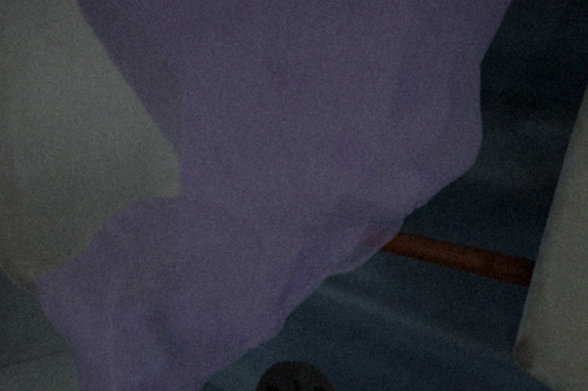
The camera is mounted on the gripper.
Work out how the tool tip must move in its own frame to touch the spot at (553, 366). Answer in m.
right 0.20 m / down 0.16 m / forward 0.16 m
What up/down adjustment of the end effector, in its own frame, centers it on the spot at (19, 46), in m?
up 0.06 m
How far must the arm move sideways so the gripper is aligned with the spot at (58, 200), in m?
left 0.08 m
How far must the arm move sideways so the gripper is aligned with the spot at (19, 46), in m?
left 0.09 m
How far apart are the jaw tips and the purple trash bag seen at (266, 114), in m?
0.14 m
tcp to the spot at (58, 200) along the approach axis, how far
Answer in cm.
7 cm
